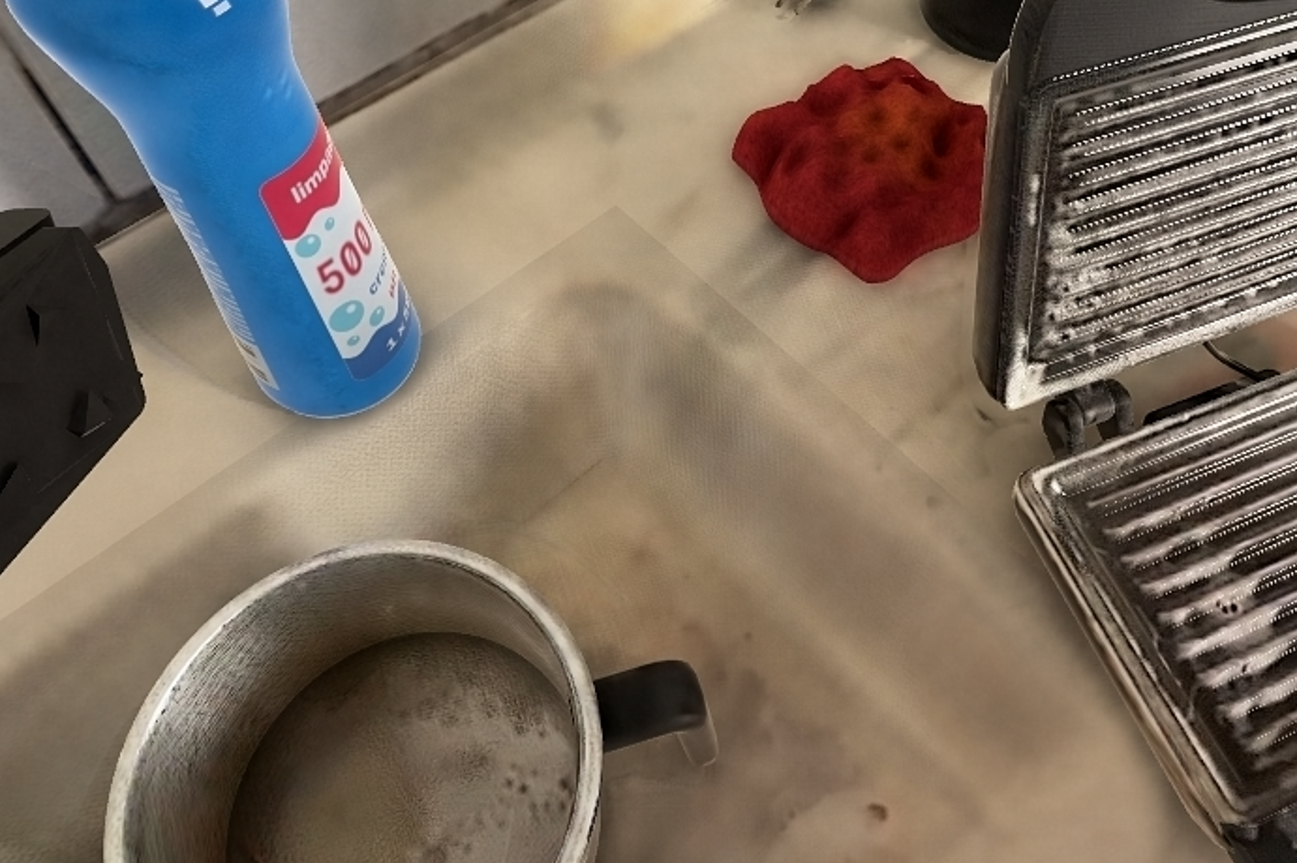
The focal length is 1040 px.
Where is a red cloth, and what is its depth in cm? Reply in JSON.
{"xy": [881, 145], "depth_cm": 48.9}
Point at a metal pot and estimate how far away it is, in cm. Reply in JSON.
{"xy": [451, 674], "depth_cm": 42.6}
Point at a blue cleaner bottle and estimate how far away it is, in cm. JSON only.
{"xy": [188, 45], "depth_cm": 27.0}
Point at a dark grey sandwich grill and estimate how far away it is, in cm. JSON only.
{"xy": [1102, 207], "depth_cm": 34.7}
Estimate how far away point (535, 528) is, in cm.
51.1
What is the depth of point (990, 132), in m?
0.33
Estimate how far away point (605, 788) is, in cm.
44.8
